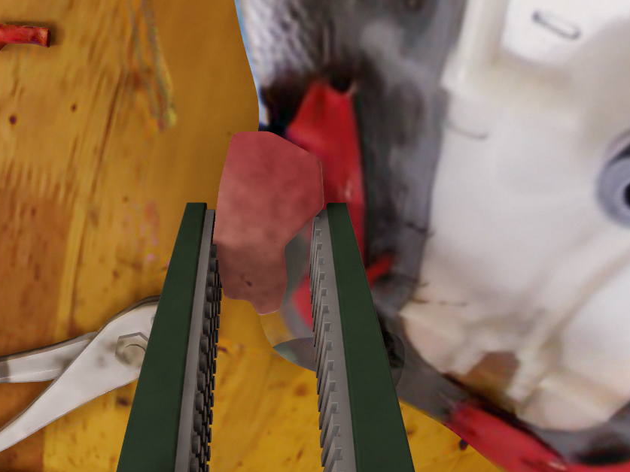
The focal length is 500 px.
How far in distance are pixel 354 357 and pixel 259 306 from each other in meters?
0.048

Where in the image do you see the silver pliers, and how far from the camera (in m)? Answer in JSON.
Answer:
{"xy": [104, 367], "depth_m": 0.157}

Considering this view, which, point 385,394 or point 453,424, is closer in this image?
point 385,394

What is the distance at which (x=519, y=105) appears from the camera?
8.7 cm

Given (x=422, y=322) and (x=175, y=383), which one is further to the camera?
(x=422, y=322)

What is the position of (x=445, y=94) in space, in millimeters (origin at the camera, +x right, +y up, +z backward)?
(26, 28, -94)

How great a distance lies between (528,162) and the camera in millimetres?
91

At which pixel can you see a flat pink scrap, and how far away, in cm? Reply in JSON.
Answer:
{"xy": [271, 171], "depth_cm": 9.8}

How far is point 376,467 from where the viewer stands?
0.071 m

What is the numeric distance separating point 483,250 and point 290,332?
0.070 metres

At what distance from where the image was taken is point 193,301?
0.093 meters

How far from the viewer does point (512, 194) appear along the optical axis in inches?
3.90

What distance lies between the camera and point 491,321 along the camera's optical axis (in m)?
0.133

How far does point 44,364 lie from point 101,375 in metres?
0.023

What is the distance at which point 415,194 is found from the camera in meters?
0.119

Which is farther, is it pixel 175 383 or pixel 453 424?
pixel 453 424

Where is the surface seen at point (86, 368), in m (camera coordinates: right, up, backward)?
(-0.079, -0.048, -0.156)

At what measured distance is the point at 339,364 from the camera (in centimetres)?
8.6

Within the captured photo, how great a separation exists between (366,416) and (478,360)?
0.260 feet
